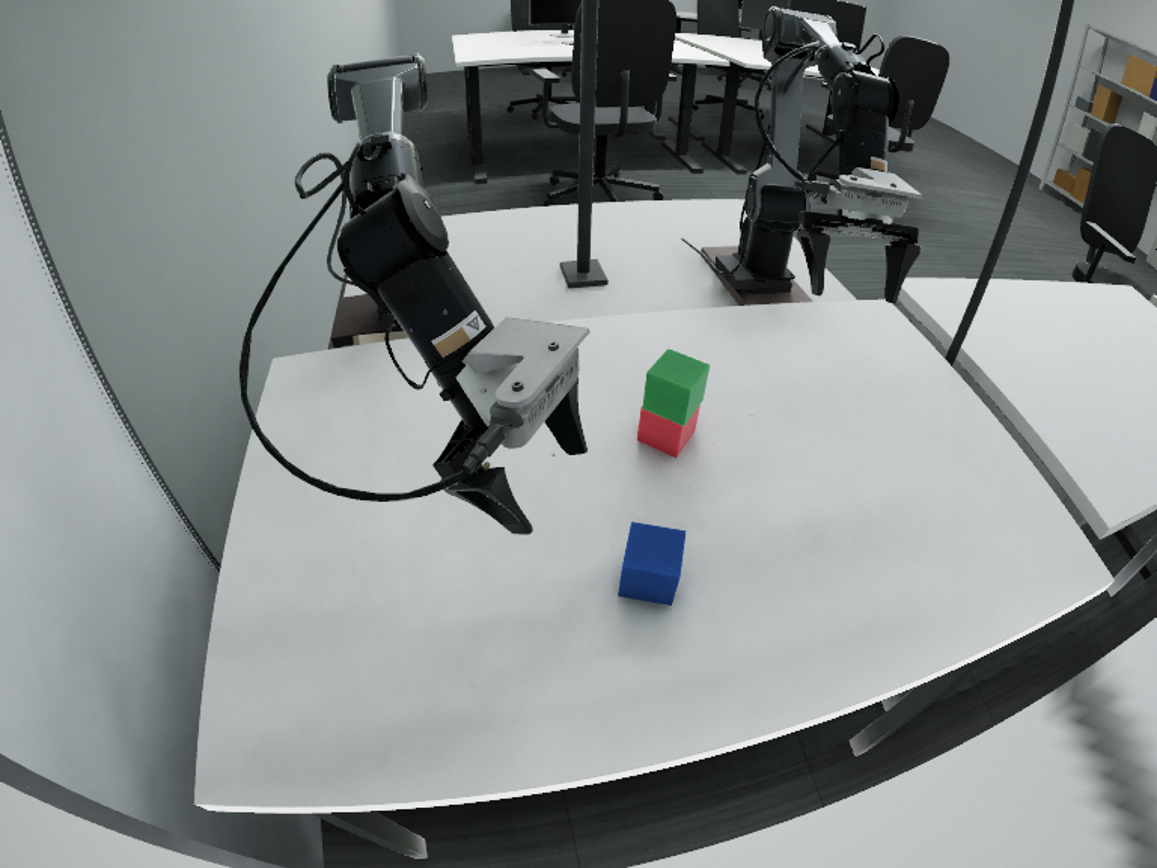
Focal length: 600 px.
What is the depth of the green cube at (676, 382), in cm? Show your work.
Actual size ≈ 7.0 cm
Edges: (662, 417), (687, 355)
Size in pixels = sqrt((687 - 662)^2 + (417 - 355)^2) = 67 px
Depth = focal length * actual size / size in pixels = 600 * 7.0 / 67 = 62.7 cm
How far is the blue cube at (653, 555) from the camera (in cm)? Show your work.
Actual size ≈ 6.9 cm
Edges: (646, 600), (659, 525)
Size in pixels = sqrt((659 - 646)^2 + (600 - 525)^2) = 76 px
Depth = focal length * actual size / size in pixels = 600 * 6.9 / 76 = 54.5 cm
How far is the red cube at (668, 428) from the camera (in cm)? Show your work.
Actual size ≈ 6.5 cm
Edges: (638, 425), (694, 432)
Size in pixels = sqrt((694 - 638)^2 + (432 - 425)^2) = 56 px
Depth = focal length * actual size / size in pixels = 600 * 6.5 / 56 = 69.6 cm
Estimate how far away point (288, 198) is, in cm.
159.1
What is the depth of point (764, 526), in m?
0.58
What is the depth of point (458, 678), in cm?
46.4
